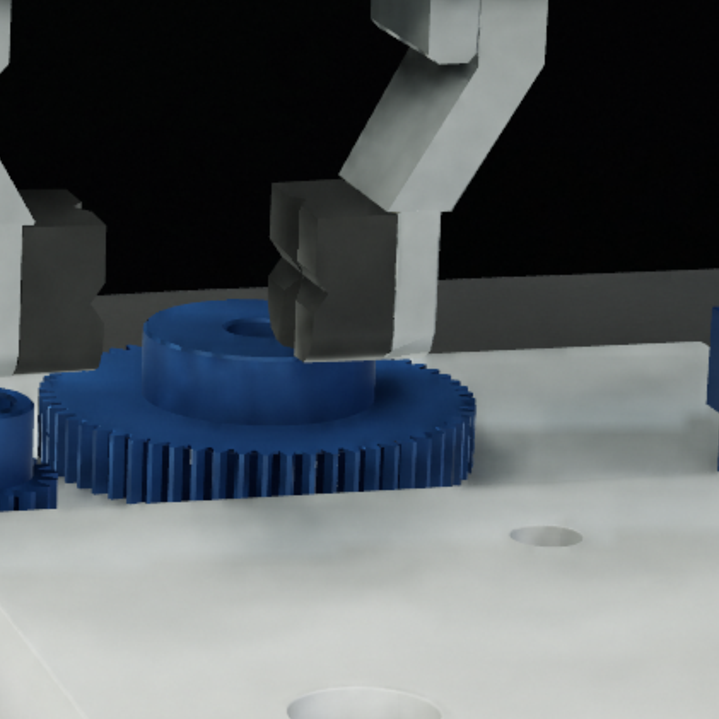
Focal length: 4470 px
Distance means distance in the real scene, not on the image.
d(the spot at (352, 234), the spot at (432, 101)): 1.8 cm
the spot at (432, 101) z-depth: 49.9 cm
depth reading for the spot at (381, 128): 50.8 cm
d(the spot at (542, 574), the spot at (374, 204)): 7.1 cm
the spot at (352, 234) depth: 49.6 cm
